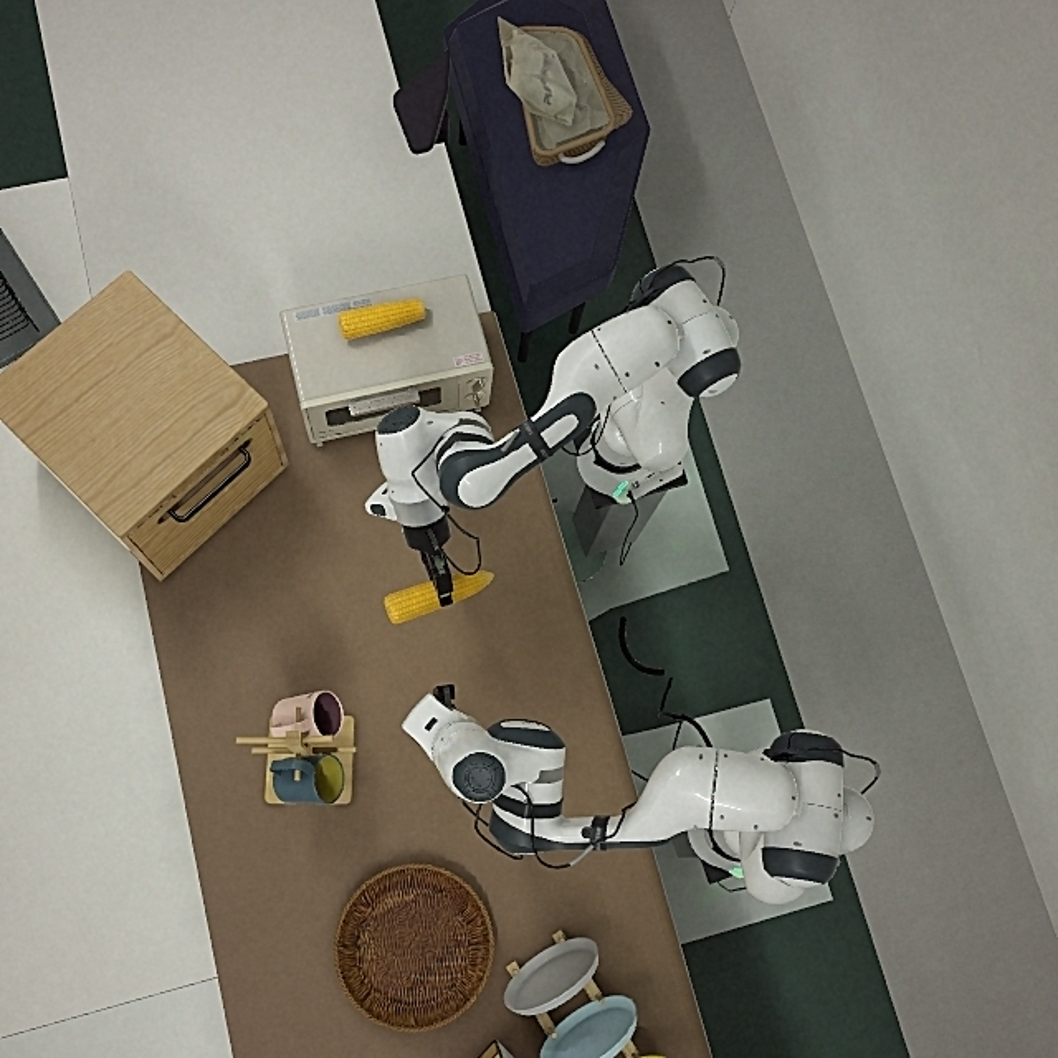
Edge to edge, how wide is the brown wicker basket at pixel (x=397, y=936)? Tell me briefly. I'd say 0.28 meters.
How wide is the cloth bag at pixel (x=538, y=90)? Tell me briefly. I'd say 0.13 meters.
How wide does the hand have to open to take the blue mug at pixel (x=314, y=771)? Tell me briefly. I'd say 0.08 meters.
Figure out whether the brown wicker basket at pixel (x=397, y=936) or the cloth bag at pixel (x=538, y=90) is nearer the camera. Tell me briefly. Going with the brown wicker basket.
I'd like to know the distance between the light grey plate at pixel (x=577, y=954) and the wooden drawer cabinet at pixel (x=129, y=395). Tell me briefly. Close to 1.22 meters.
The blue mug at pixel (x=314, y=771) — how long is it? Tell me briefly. That's around 0.12 meters.
